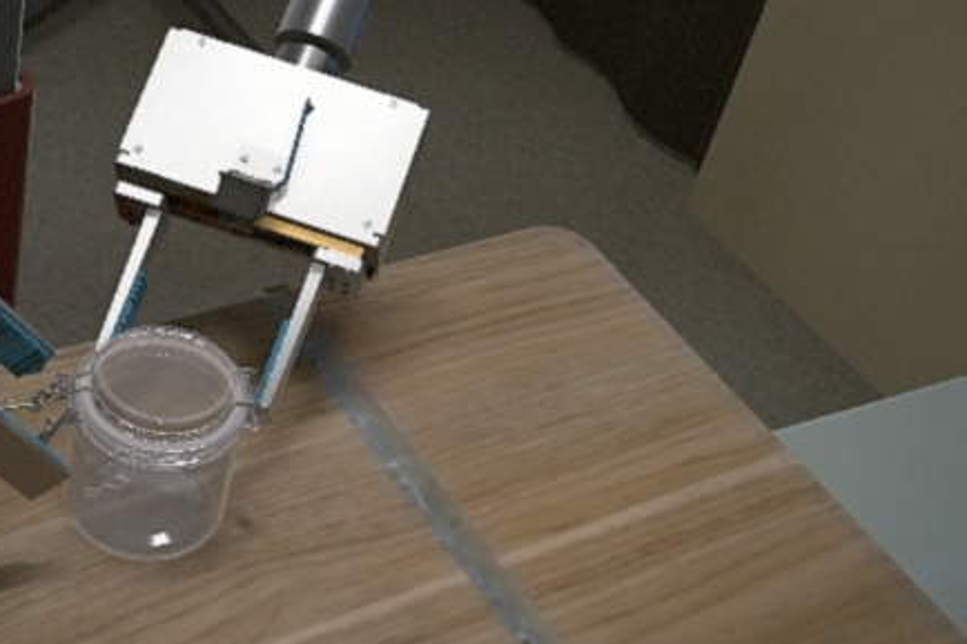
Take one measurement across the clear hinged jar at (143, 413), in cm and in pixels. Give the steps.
Physical span ≈ 10.8 cm
Opposite edges: (99, 345), (217, 527)
Span in the image = √((217 − 99)² + (527 − 345)²) = 217 px
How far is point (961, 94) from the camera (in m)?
2.241
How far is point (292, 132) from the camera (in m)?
0.920
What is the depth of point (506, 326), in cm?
104.3
